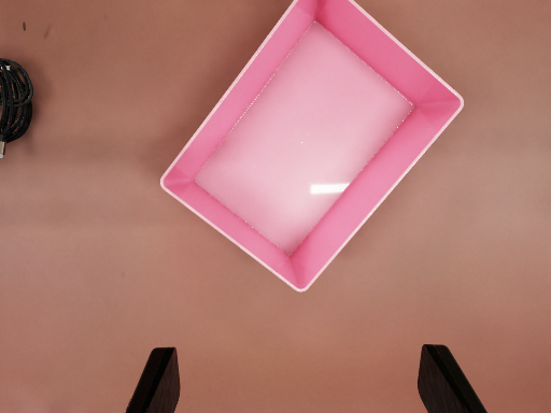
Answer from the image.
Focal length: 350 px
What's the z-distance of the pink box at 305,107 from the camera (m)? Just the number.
0.538
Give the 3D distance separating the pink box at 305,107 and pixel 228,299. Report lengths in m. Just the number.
0.335
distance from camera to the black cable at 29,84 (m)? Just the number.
0.505
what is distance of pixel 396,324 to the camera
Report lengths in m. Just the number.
0.607
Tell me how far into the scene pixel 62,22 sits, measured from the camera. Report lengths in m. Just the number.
0.513
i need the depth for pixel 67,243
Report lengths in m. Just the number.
0.570
